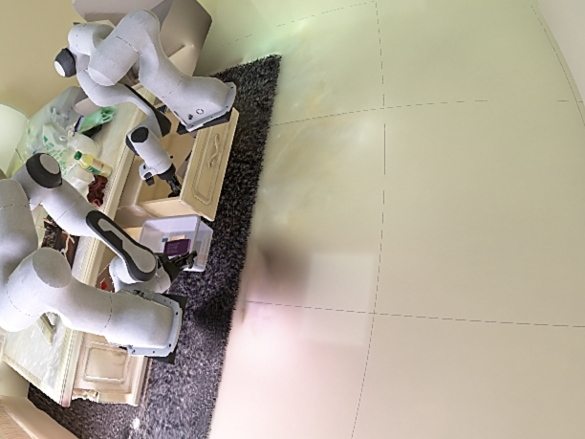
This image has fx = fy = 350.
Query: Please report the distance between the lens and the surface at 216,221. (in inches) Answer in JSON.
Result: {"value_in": 58.2}
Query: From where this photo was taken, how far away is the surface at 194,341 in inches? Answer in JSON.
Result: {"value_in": 50.1}
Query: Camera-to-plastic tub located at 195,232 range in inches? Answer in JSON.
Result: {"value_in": 48.7}
